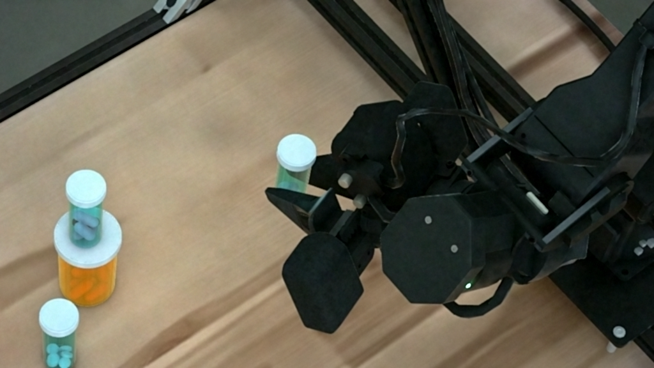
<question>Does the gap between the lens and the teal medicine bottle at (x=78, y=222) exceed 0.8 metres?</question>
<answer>Yes.</answer>
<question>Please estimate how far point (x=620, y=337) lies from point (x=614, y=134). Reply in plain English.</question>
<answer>They're about 0.25 metres apart.</answer>
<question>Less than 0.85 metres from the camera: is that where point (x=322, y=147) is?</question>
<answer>No.</answer>
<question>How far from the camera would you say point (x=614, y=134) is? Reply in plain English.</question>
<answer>Looks like 1.16 metres.</answer>
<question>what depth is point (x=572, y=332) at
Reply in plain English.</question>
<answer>Maybe 1.40 metres.</answer>
